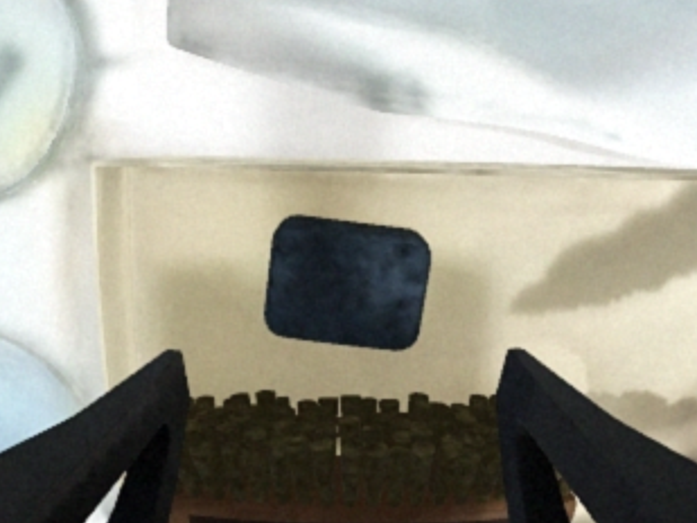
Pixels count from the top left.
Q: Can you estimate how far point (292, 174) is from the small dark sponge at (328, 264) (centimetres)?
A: 3.8 cm
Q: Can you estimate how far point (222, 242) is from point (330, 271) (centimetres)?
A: 4.6 cm
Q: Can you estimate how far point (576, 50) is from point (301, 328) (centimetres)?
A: 11.6 cm
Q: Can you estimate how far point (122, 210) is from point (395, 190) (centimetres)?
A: 9.3 cm
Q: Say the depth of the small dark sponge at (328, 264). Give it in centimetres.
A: 17.4 cm
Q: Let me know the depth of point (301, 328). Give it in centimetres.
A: 17.8 cm
